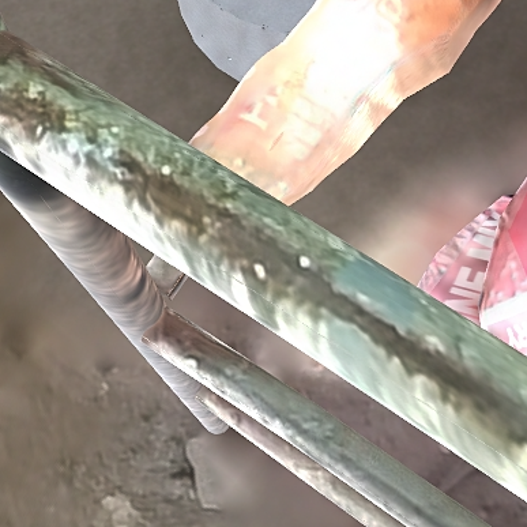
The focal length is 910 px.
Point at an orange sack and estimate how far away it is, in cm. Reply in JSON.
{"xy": [356, 36], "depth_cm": 76.4}
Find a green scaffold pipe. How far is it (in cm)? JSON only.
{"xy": [448, 386], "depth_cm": 27.7}
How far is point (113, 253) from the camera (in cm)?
54.9
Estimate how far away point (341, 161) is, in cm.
81.5
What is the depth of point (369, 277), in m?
0.292
